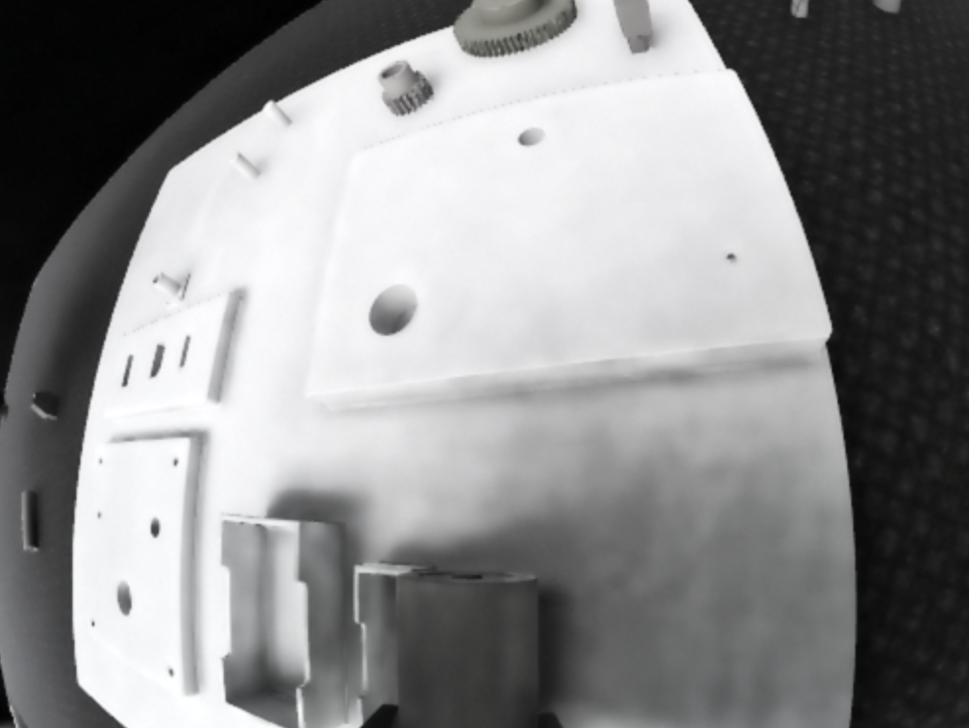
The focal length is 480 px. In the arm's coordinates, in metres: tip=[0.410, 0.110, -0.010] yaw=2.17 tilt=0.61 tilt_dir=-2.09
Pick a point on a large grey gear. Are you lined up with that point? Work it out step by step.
Large grey gear: pixel (510, 12)
Spot straight below the gripper: (484, 704)
Offset right in the image ≈ 0.009 m
Offset up in the image ≈ 0.264 m
Image right, in the arm's axes = (cos(yaw), sin(yaw)) = (cos(2.17), sin(2.17)) = (-0.564, 0.826)
Image up, in the arm's axes = (-sin(yaw), cos(yaw)) = (-0.826, -0.564)
Move = offset right × image right + offset up × image up = 0.009 × (-0.564, 0.826) + 0.264 × (-0.826, -0.564) = (-0.223, -0.141) m
New position = tip + move = (0.410, 0.110) + (-0.223, -0.141) = (0.187, -0.031) m
Distance to move = √((-0.223)² + (-0.141)²) = 0.264 m
Lined up (within 0.02 m)? 0.264 ≥ 0.02, so no
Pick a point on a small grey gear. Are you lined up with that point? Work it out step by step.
Small grey gear: pixel (399, 103)
Spot straight below the gripper: (484, 704)
Offset right in the image ≈ -0.048 m
Offset up in the image ≈ 0.226 m
Image right, in the arm's axes = (cos(yaw), sin(yaw)) = (cos(2.17), sin(2.17)) = (-0.564, 0.826)
Image up, in the arm's axes = (-sin(yaw), cos(yaw)) = (-0.826, -0.564)
Move = offset right × image right + offset up × image up = -0.048 × (-0.564, 0.826) + 0.226 × (-0.826, -0.564) = (-0.160, -0.167) m
New position = tip + move = (0.410, 0.110) + (-0.160, -0.167) = (0.250, -0.057) m
Distance to move = √((-0.160)² + (-0.167)²) = 0.231 m
Lined up (within 0.02 m)? 0.231 ≥ 0.02, so no
